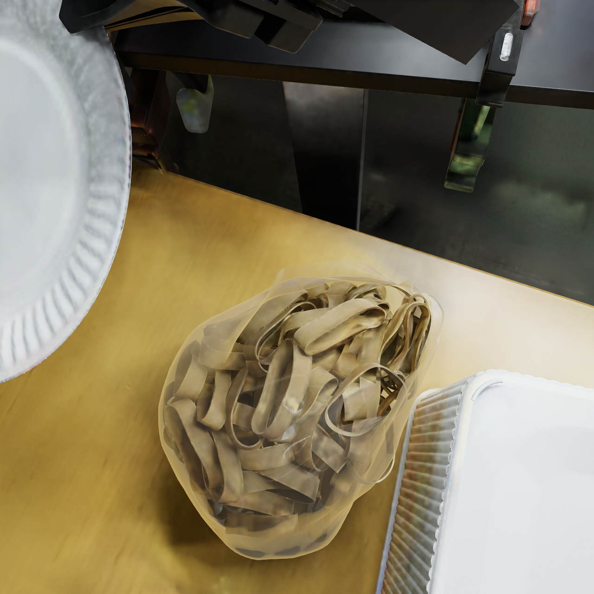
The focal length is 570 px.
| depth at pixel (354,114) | 0.56 metres |
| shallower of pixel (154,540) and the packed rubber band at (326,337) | the packed rubber band at (326,337) |
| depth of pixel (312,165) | 0.67 metres |
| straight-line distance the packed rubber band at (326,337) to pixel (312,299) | 0.04 metres |
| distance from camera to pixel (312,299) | 0.36 metres |
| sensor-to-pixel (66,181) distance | 0.28 metres |
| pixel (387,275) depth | 0.48 metres |
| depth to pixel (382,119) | 1.36 metres |
